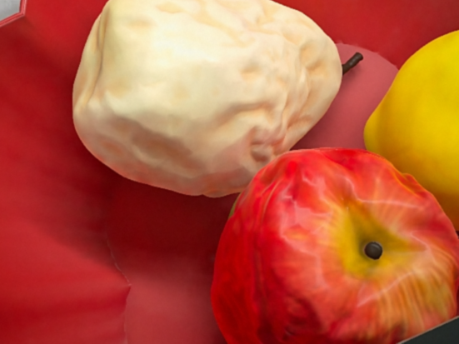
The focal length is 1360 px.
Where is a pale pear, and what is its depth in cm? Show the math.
Position in the image: (246, 97)
Endpoints: (99, 15), (289, 148)
Size in the image = √((289 - 99)² + (148 - 15)²) = 232 px
True size ≈ 7.1 cm
Depth = focal length · true size / size in the image = 1360 · 7.1 / 232 = 41.6 cm
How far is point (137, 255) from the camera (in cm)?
43.5
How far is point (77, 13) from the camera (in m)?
0.426
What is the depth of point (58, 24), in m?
0.419
